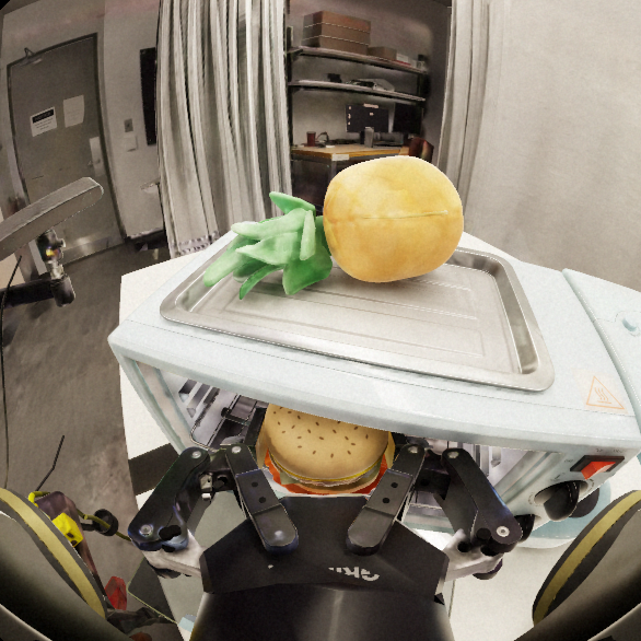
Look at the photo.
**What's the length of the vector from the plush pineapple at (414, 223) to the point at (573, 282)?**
164 millimeters

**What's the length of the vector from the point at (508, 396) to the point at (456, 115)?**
1213 millimeters

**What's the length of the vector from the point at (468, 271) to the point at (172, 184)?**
1756 millimeters

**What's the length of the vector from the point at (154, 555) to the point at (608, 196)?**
1118 millimeters

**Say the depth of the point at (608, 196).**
579 millimeters

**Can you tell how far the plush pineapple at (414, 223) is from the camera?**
159 millimeters

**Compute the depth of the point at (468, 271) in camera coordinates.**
226 millimeters

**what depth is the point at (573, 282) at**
197 millimeters

